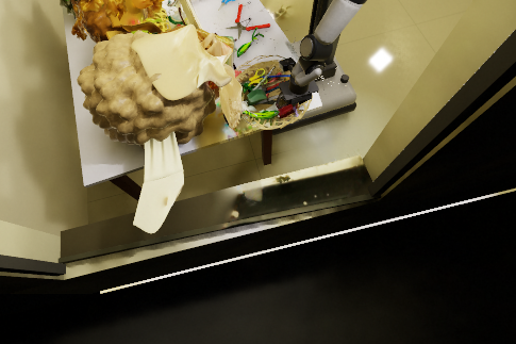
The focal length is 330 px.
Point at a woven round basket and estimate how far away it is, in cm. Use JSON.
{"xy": [249, 71], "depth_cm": 121.1}
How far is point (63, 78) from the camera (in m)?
1.97
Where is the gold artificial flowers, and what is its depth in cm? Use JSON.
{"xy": [93, 16], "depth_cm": 117.2}
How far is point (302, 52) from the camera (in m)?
0.84
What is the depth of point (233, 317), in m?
1.59
